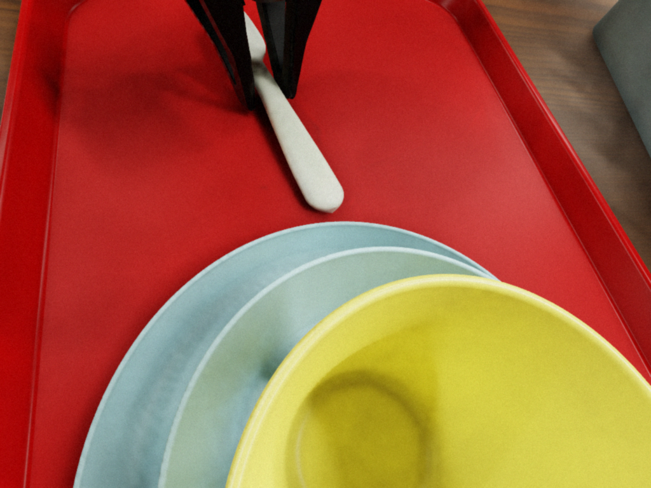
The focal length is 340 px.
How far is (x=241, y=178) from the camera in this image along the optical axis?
18.3 cm

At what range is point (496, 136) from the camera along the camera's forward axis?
0.737 ft

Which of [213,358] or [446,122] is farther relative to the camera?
[446,122]

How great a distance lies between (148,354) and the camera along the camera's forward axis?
12.8 centimetres

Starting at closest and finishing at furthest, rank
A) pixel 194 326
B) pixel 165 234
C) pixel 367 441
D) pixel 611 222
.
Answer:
pixel 367 441
pixel 194 326
pixel 165 234
pixel 611 222

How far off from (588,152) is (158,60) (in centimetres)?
28.9

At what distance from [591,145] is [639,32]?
0.10 meters

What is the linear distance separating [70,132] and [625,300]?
0.998 ft

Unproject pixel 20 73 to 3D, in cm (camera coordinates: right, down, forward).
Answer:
(-15.3, -8.5, 17.2)

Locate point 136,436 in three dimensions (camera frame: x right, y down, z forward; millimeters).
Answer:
(-69, 70, 125)

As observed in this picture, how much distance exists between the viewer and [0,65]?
0.643 feet

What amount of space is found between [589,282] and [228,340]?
19.5cm

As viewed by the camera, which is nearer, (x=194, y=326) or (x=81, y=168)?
(x=194, y=326)

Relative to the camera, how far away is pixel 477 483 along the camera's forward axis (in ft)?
0.33

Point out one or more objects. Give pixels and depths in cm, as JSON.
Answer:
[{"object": "white spoon", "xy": [320, 191], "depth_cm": 17.9}]

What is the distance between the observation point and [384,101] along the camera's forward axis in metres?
0.22

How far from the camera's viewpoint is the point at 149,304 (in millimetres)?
150

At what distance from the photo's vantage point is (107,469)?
11.4 centimetres
